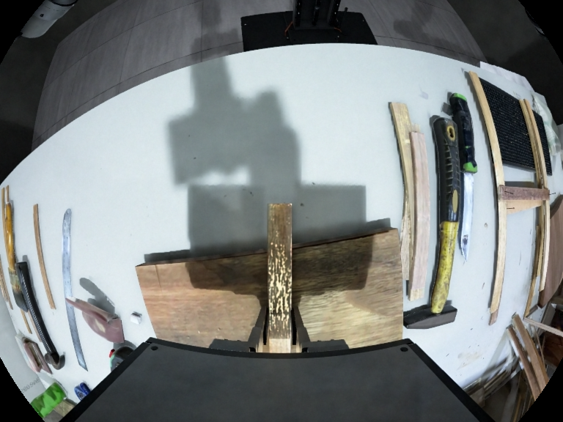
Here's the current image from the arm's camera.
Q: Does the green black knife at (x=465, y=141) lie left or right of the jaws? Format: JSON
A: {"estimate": "right"}
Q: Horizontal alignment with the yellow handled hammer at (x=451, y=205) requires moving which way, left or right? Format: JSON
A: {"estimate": "right"}
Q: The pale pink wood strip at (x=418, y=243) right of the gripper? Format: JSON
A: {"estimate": true}
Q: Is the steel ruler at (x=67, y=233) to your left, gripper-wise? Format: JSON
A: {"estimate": true}
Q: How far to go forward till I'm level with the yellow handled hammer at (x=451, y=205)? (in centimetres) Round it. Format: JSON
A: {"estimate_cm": 1}
